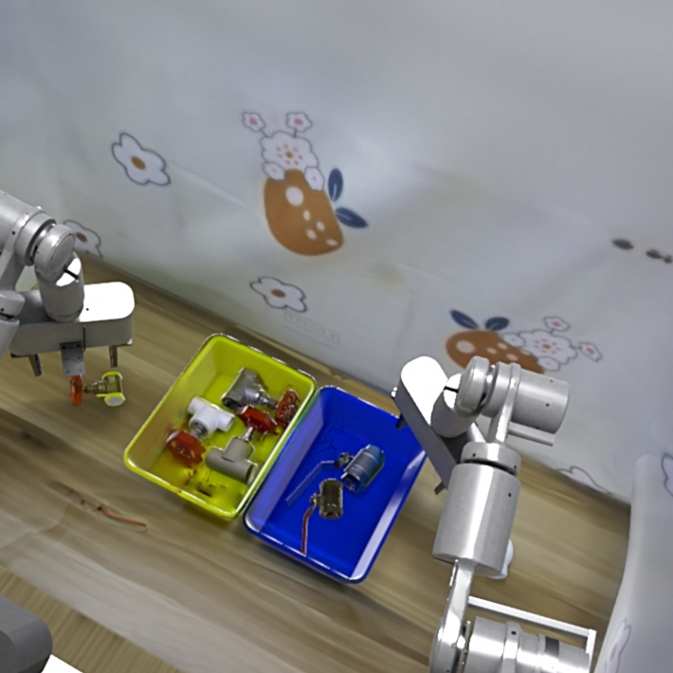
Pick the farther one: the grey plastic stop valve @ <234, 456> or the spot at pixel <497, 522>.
the grey plastic stop valve @ <234, 456>

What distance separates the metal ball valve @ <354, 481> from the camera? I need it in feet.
about 4.5 ft

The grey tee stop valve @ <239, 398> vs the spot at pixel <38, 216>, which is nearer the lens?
the spot at pixel <38, 216>

